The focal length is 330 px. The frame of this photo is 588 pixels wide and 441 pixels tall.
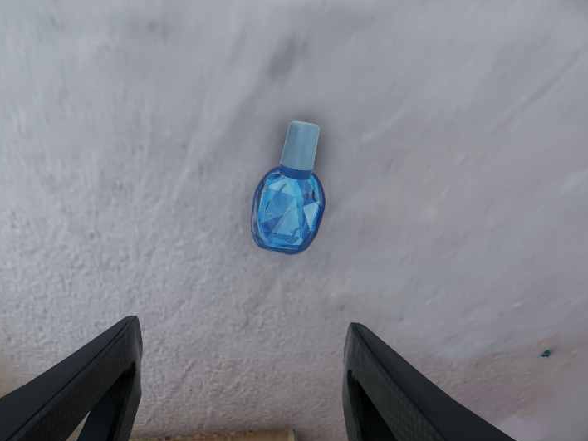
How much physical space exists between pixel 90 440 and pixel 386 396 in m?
0.067

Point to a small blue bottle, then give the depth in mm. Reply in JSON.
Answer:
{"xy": [293, 216], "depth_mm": 139}

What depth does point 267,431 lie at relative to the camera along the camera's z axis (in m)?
0.217

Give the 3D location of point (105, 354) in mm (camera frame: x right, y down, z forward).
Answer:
(-42, 29, 67)

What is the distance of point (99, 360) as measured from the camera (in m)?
0.065

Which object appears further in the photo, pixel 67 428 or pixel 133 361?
pixel 133 361

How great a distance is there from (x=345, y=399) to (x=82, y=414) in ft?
0.209

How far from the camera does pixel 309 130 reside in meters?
0.126

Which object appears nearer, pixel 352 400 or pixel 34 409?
pixel 34 409

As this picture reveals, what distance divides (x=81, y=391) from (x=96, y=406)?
2.5 cm

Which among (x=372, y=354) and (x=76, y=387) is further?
(x=372, y=354)

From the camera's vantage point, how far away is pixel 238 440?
0.212m

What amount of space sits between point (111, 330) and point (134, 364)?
0.012 m

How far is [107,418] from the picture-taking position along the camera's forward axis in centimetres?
7.5

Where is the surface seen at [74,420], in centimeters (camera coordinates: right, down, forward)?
(-4.1, 3.7, 5.6)

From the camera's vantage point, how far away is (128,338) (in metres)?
0.080

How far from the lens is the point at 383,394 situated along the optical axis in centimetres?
7.1

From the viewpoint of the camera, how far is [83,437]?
72 mm
